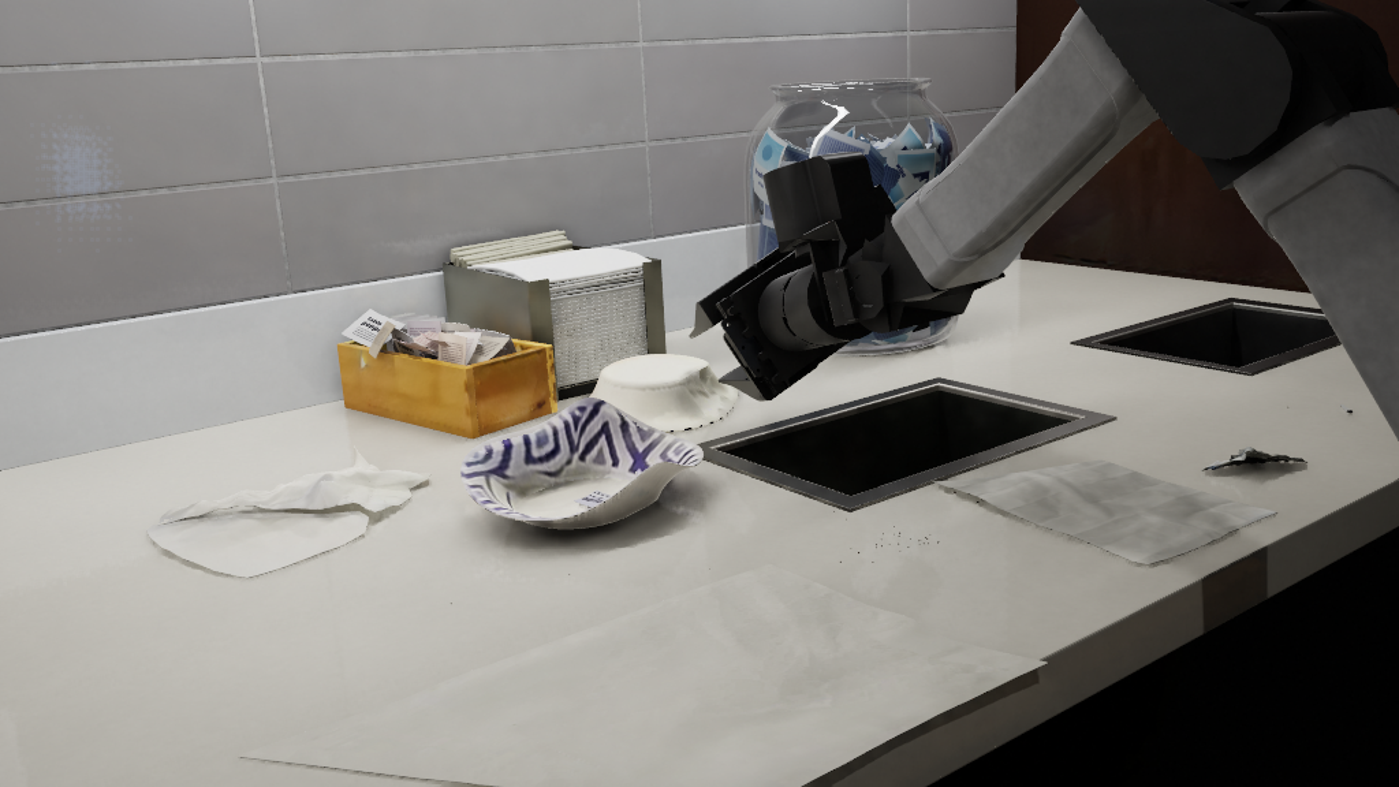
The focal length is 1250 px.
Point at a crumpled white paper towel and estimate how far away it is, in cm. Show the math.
Pixel: (215, 540)
Endpoints: (176, 556), (416, 473)
Size in the image = sqrt((416 - 176)^2 + (556 - 473)^2) = 254 px
True size: about 17.4 cm
Distance from the camera = focal length * true size / size in the image = 1250 * 17.4 / 254 = 85.6 cm
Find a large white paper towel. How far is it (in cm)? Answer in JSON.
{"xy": [765, 713], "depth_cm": 56.1}
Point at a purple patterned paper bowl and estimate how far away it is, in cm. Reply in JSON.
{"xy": [559, 470], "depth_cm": 87.8}
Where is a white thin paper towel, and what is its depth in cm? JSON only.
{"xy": [1142, 525], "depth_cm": 75.2}
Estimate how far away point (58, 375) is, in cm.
100.0
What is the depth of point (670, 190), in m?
1.35
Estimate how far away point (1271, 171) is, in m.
0.56
